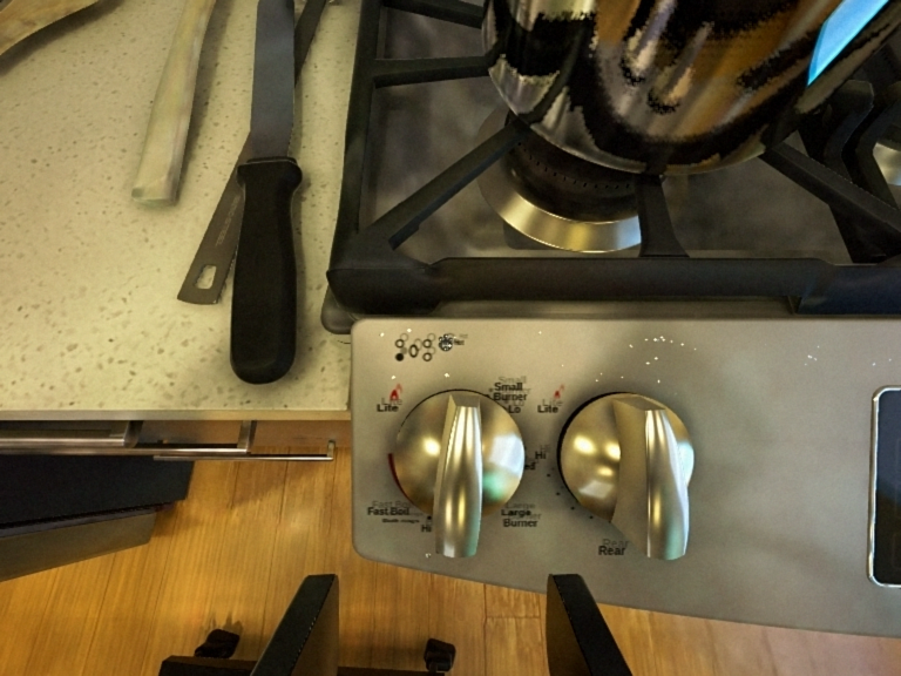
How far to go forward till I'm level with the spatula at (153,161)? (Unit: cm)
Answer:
14.0
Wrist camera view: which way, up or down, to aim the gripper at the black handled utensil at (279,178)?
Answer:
up
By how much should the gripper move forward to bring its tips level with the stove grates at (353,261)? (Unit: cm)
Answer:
7.8
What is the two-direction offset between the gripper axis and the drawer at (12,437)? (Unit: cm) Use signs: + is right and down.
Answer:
(-29.4, 1.2)
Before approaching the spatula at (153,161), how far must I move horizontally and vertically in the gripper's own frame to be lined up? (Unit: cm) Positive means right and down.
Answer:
(-17.4, -15.9)
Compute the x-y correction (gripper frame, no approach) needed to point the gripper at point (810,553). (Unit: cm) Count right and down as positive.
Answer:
(15.8, 3.8)
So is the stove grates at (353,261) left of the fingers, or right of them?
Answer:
left
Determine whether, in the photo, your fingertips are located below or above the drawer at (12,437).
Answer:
below
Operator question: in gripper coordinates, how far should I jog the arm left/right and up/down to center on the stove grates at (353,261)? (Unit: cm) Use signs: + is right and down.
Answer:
(-4.0, -8.9)
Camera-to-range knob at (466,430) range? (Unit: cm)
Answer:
12.2
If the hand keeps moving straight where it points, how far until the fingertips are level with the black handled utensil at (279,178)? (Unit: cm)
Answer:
12.7
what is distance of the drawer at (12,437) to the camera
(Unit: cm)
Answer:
24.4
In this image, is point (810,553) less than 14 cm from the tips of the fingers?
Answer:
no
